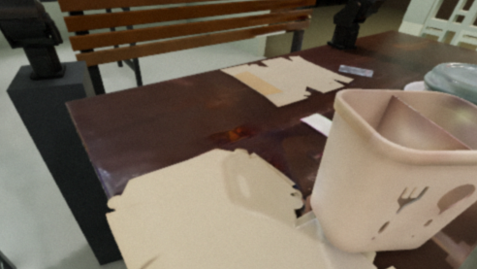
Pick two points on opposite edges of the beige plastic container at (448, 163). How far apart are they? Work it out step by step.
True span ~ 14.4 cm
Opposite edges: (426, 241), (430, 91)
Span in the image = sqrt((430 - 426)**2 + (241 - 91)**2) = 150 px
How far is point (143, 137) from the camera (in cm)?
40.3
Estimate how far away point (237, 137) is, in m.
0.41
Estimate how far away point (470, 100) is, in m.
0.24
